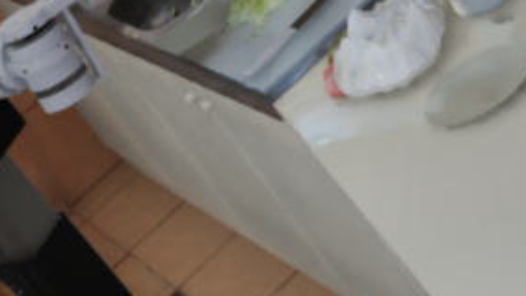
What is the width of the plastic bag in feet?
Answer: 0.8 feet.
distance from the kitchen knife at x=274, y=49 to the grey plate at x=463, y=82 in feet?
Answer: 1.8 feet.
